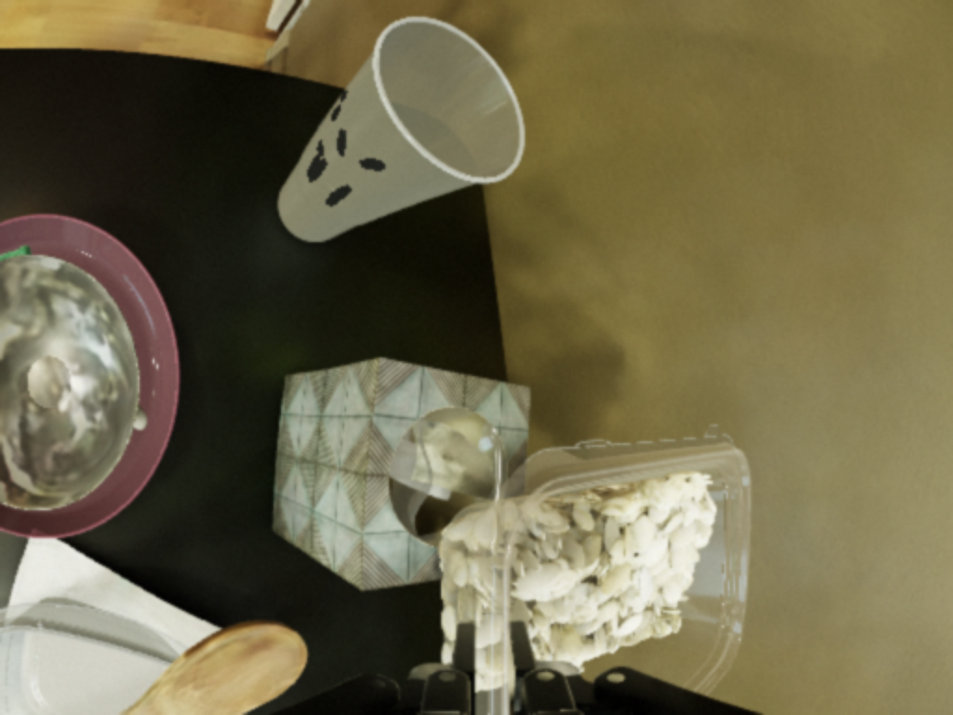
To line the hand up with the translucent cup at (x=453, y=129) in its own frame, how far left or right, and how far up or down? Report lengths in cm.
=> Left by 2.0 centimetres / up by 26.2 centimetres.
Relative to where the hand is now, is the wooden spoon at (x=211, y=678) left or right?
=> Left.
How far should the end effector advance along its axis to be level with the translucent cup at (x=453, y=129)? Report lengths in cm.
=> 8.4 centimetres.
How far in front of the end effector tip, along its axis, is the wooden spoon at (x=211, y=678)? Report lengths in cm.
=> 1.4 centimetres.
